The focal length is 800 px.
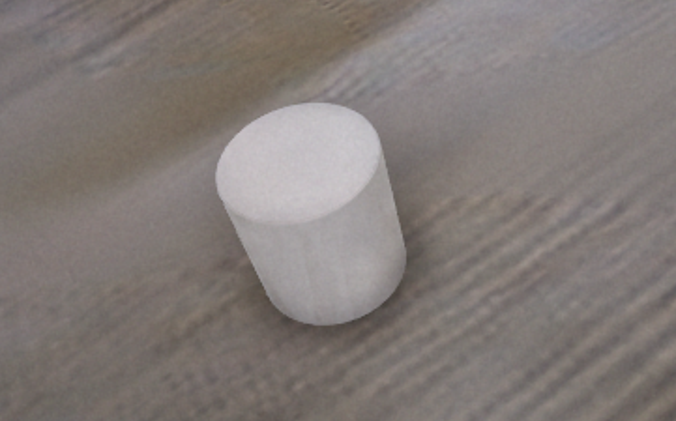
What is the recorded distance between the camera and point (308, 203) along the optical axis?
0.130 metres

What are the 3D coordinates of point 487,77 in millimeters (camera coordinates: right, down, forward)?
(35, -31, 187)

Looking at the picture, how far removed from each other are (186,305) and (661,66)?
0.116m

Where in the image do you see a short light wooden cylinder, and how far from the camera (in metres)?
(336, 246), 0.133 metres

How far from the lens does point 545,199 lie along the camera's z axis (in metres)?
0.159

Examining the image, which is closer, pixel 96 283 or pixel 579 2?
pixel 96 283

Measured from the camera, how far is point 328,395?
0.140m

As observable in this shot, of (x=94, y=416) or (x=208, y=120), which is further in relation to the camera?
(x=208, y=120)

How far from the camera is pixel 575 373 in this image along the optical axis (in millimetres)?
132

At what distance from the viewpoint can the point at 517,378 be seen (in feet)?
0.439

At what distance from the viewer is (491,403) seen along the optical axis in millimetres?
132

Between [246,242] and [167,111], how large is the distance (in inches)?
2.97

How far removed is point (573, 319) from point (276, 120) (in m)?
0.064

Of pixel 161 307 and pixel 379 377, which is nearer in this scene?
pixel 379 377

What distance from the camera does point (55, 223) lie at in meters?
0.184

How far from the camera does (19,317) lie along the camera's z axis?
0.168 meters

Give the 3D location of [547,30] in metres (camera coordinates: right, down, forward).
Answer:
(0.051, -0.043, 0.194)
